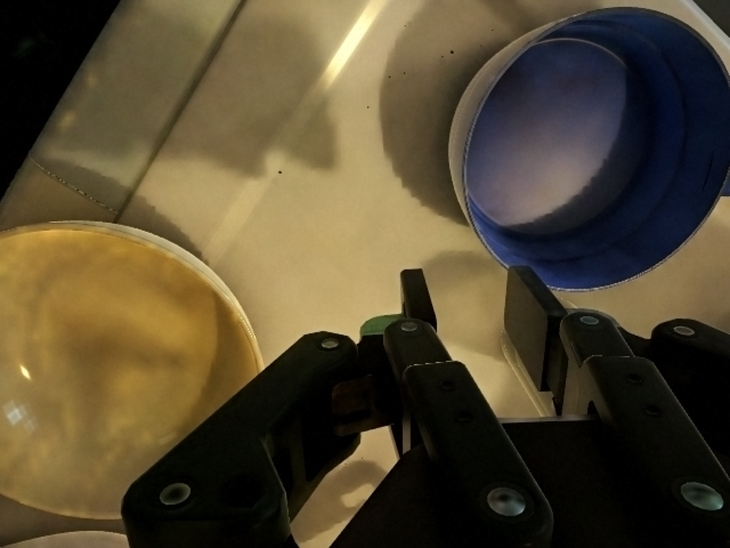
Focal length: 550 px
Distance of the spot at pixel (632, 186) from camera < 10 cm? no
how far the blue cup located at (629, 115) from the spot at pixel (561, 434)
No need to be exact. 20 cm
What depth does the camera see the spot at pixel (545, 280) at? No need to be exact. 23 cm
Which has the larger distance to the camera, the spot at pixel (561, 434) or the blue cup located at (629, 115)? the blue cup located at (629, 115)
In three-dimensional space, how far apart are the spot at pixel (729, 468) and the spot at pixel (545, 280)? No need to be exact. 15 cm
